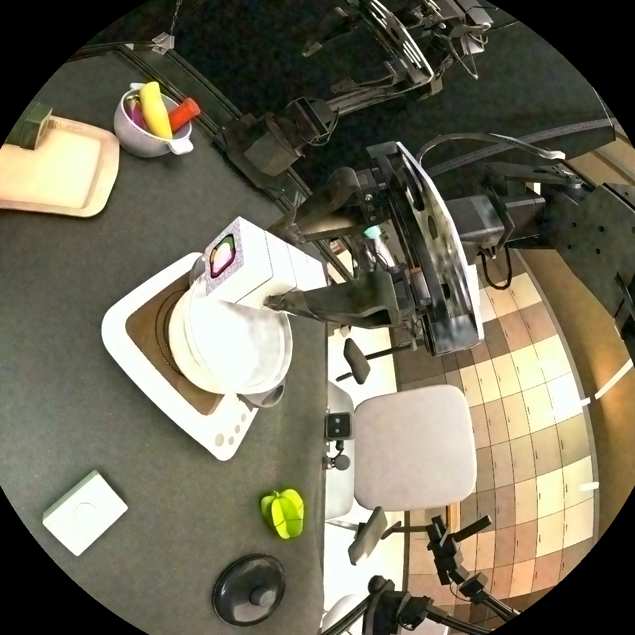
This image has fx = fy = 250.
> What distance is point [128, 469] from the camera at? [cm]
13.7 centimeters
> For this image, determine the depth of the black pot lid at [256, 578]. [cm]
15.9 centimeters
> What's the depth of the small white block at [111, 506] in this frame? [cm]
9.8 centimeters
